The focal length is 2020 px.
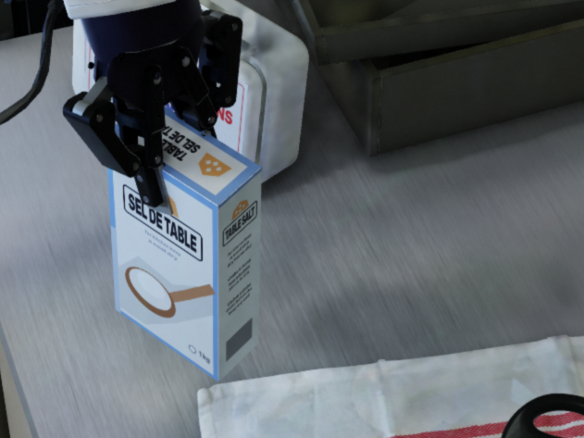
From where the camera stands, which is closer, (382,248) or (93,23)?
(93,23)

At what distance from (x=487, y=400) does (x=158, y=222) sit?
0.297 meters

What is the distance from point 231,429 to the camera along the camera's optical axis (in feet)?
4.709

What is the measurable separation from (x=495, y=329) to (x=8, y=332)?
36.1 cm

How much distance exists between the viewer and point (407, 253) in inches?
61.32

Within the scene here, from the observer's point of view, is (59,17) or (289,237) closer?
(289,237)

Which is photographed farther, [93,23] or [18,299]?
[18,299]

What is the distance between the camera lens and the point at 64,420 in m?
1.442

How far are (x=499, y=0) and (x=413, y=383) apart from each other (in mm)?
357

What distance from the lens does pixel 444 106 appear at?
1.620m

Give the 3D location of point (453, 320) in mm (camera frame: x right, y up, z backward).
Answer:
(121, -76, -1510)

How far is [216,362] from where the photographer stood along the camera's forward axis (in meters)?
1.359

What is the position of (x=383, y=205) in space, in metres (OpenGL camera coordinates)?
(0.072, 0.011, -1.593)

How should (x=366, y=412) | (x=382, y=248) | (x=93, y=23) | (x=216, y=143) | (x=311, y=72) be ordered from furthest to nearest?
(x=311, y=72) → (x=382, y=248) → (x=366, y=412) → (x=216, y=143) → (x=93, y=23)

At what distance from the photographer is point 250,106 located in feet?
4.988

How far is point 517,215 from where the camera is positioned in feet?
5.205

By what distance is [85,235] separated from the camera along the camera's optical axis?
1569 mm

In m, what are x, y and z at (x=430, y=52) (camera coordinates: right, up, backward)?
(0.117, 0.141, -1.710)

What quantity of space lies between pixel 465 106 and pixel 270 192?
0.173 meters

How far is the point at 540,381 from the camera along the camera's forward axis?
4.805ft

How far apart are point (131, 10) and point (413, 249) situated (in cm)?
48.0

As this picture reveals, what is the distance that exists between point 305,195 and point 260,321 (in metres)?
0.137

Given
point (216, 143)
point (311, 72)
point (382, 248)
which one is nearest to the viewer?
point (216, 143)
